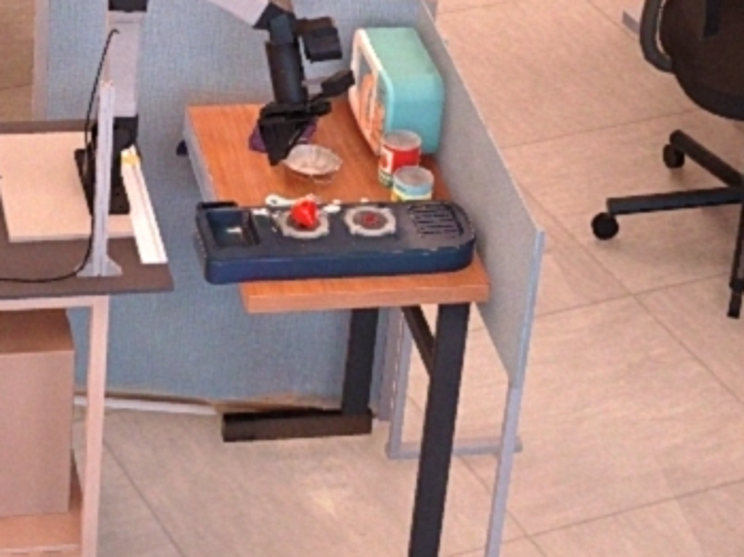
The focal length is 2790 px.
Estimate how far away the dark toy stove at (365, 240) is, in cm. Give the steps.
Real span: about 45.5 cm
Edges: (193, 242), (475, 239)
Span in pixels = sqrt((475 - 193)^2 + (242 - 239)^2) = 282 px
Depth = focal length * real span / span in pixels = 2790 * 45.5 / 282 = 450.2 cm
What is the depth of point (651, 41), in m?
5.691
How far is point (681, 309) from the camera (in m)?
5.733
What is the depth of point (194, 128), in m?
4.797
